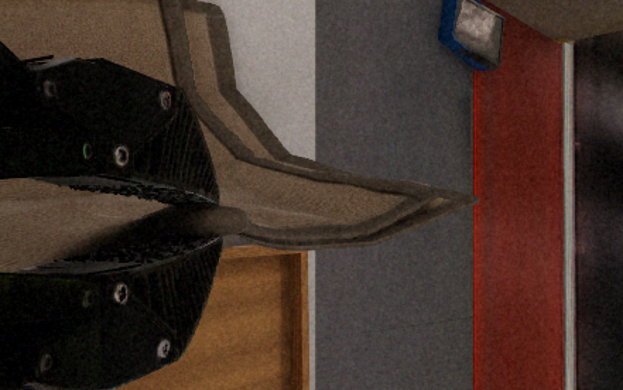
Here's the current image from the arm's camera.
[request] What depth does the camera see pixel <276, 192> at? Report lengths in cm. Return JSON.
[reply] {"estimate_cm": 34.9}
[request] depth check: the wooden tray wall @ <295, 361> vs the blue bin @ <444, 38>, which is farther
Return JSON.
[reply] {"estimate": "blue bin"}
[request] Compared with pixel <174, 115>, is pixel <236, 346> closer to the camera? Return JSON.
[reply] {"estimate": false}
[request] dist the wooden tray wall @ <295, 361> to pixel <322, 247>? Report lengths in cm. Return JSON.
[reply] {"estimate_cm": 30.0}
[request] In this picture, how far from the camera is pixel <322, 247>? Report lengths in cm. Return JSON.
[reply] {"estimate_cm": 26.0}
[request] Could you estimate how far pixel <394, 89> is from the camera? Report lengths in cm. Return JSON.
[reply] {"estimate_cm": 190.4}
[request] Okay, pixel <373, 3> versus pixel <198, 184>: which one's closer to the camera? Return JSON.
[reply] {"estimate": "pixel <198, 184>"}
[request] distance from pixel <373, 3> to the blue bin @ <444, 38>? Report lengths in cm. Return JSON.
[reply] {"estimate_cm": 33.8}
